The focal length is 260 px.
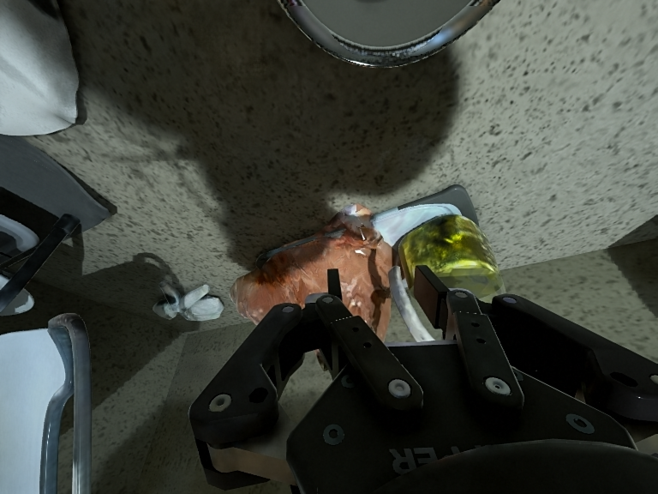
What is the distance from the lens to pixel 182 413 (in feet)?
1.84

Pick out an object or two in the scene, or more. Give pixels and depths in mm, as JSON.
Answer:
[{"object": "dish rack", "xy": [23, 239], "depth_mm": 287}]

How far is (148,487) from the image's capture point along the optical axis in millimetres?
504

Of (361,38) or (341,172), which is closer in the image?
(361,38)

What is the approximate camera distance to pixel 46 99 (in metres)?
0.20

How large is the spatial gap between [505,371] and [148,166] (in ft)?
1.08

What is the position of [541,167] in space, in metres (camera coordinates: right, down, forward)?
(0.214, -0.080, 0.263)

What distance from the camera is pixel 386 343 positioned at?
0.10 meters

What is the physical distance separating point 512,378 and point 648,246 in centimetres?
46.8

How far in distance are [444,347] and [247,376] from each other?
0.220 ft

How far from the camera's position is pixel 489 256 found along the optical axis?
0.28 metres

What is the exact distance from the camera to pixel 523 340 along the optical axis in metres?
0.12

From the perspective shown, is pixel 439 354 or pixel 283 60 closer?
pixel 439 354

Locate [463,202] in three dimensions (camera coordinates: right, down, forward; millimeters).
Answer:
(150, -49, 291)

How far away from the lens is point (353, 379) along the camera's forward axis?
3.15 inches

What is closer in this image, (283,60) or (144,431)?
(283,60)

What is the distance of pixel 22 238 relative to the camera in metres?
0.29

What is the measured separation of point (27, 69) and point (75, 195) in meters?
0.14
